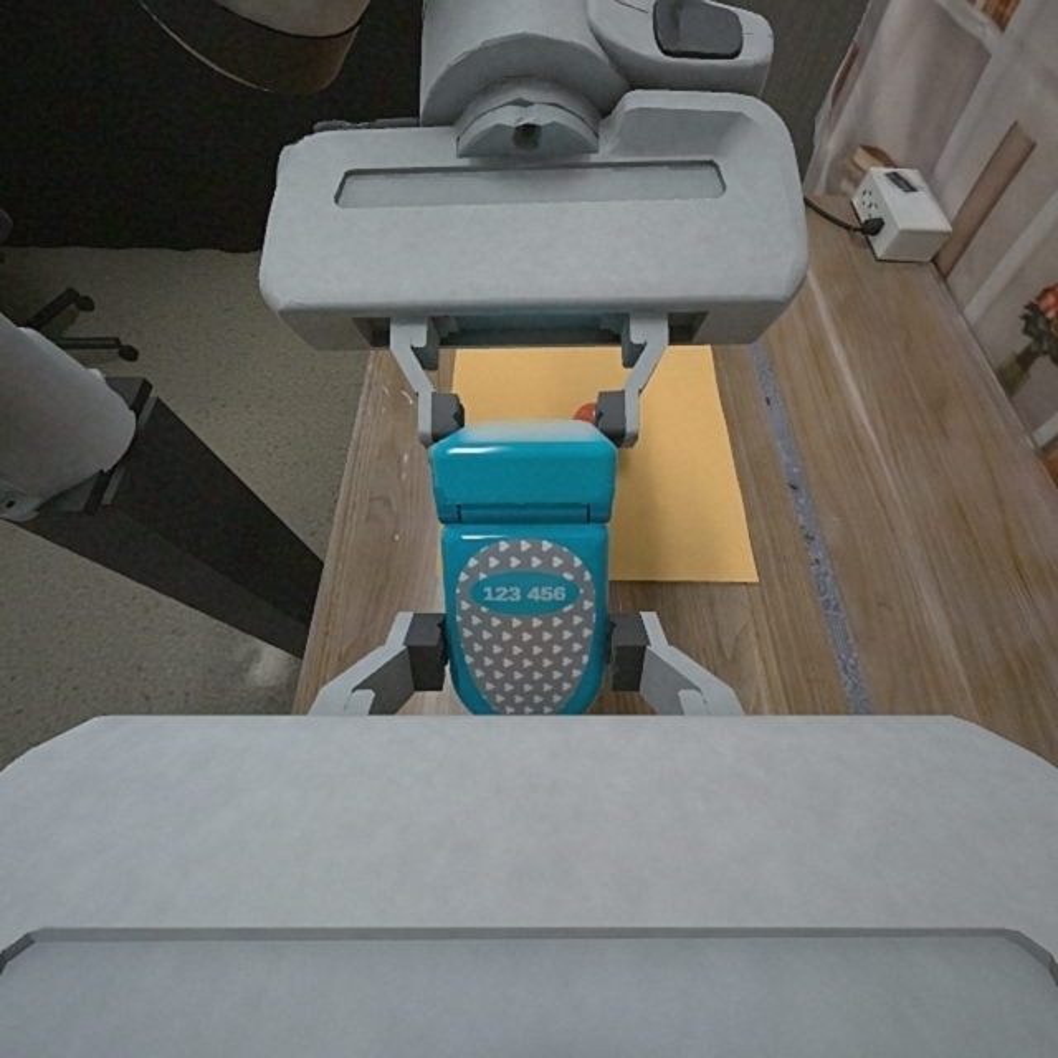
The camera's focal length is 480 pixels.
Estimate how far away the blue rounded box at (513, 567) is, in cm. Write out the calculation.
Physical span ≈ 4.8 cm
Endpoints: (441, 567), (610, 567)
Span in the image = 610 - 441 = 169 px
Depth = focal length · physical span / span in the image = 480 · 4.8 / 169 = 13.6 cm
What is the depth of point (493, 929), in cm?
6.8
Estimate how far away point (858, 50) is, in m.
0.71
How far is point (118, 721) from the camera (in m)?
0.10
